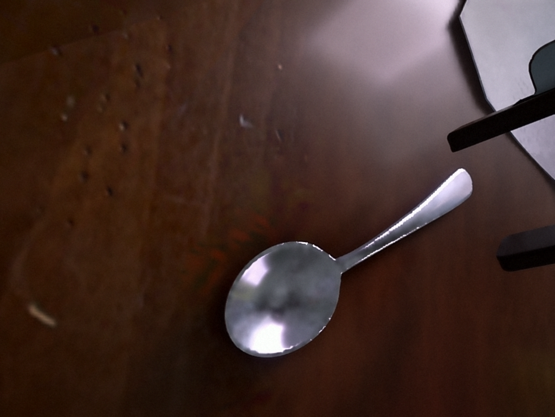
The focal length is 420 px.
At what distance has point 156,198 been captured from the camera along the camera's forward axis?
0.387 ft

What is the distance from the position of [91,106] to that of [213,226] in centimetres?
4.7

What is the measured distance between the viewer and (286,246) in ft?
0.42

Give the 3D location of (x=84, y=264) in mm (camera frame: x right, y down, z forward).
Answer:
(-48, 14, 106)

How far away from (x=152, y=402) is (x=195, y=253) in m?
0.04

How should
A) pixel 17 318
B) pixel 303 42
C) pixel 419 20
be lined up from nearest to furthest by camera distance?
pixel 17 318, pixel 303 42, pixel 419 20

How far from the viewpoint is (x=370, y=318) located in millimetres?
147

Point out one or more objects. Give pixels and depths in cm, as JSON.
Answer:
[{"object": "silver spoon", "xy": [263, 300], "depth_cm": 12.5}]

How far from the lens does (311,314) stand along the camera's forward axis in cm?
13.0

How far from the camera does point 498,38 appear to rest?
0.703ft

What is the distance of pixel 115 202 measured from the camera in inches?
4.43

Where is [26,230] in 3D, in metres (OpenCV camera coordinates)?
(-0.060, 0.005, 0.101)

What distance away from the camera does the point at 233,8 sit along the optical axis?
14.3cm

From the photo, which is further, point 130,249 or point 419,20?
point 419,20

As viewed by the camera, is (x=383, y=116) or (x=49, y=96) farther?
(x=383, y=116)

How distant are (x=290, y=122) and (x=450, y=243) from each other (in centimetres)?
8.5

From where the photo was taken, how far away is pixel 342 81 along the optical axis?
0.16m

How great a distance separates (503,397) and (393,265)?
0.08m
